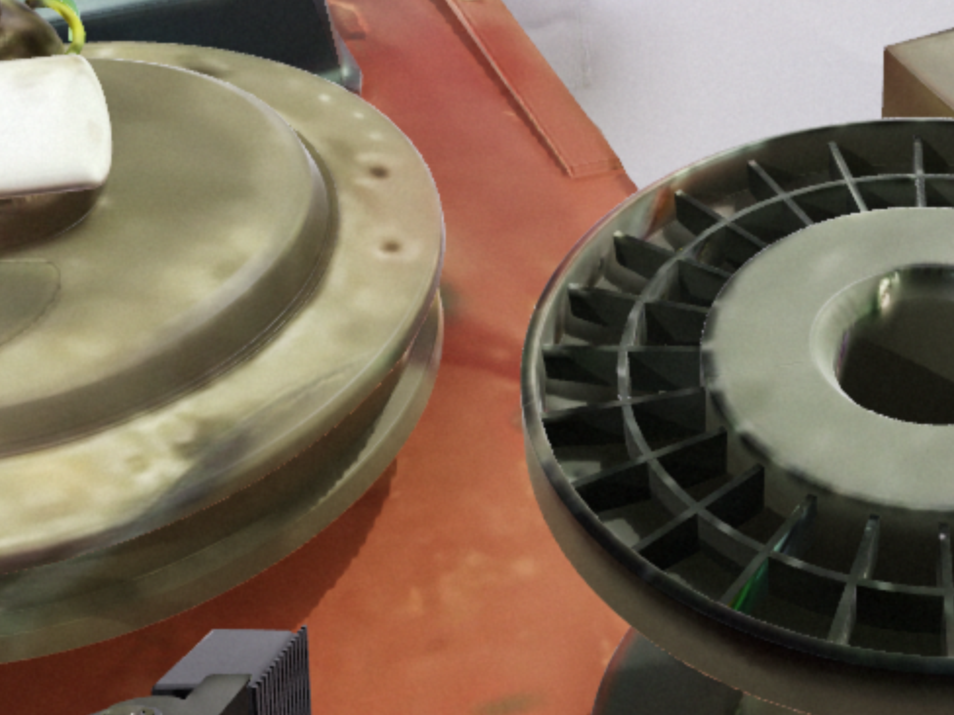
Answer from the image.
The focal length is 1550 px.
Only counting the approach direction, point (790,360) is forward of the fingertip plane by four inches.
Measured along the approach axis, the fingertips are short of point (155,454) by seven inches.
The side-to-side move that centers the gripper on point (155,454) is four inches left.
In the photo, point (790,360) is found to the right of the gripper.
